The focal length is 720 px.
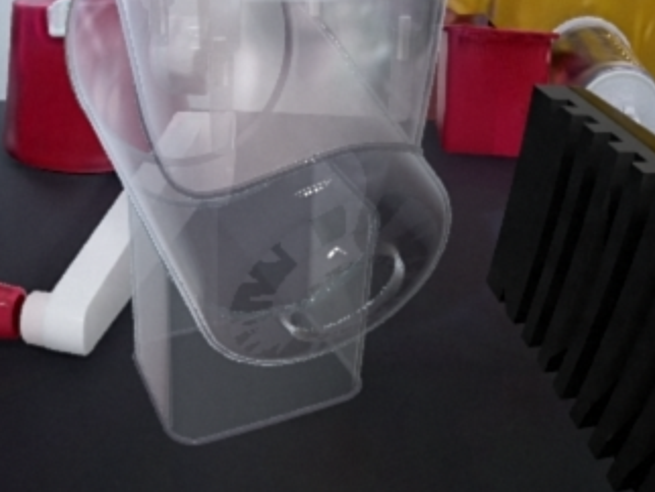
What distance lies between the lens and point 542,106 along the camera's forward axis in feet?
0.231

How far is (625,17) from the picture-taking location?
432 mm

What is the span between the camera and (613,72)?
364 mm

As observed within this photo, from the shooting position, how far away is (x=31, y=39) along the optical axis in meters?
0.331

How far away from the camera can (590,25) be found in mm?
415

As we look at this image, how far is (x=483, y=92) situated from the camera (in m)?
0.393

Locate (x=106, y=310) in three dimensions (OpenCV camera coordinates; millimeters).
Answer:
(-78, 24, 251)

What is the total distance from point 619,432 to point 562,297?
0.015 meters

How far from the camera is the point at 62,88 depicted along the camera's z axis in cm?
33.8

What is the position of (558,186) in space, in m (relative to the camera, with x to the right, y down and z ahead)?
(0.023, -0.005, 0.069)

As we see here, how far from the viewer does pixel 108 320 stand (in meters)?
0.255

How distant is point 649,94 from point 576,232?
0.347 metres

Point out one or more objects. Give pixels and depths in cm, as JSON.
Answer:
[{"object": "clear plastic grater housing", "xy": [281, 123], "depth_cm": 14.2}]
